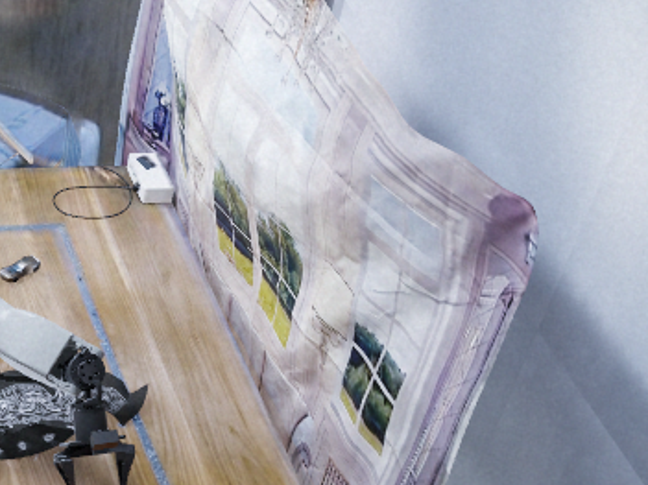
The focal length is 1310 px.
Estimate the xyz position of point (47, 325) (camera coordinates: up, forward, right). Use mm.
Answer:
(-145, 2309, -480)

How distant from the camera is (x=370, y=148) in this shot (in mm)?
2104

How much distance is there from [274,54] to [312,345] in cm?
54.3

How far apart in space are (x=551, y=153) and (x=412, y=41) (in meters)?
0.70

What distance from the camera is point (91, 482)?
2412mm

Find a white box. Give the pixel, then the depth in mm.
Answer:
[143, 168], 3129 mm

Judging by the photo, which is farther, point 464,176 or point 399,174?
point 399,174

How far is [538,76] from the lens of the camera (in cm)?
297.2

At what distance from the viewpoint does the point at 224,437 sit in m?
2.57

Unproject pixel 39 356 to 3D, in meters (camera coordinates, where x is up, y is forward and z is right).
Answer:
(-0.198, 2.290, -0.489)

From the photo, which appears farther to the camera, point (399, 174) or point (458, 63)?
point (458, 63)

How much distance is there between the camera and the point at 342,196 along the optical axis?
220.8cm

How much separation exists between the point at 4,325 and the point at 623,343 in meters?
1.27

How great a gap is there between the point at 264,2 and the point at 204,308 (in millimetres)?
717

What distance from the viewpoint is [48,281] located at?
9.256 feet

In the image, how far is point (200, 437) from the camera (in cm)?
255.3

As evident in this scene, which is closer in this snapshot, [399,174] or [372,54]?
[399,174]

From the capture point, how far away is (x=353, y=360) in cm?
235.9
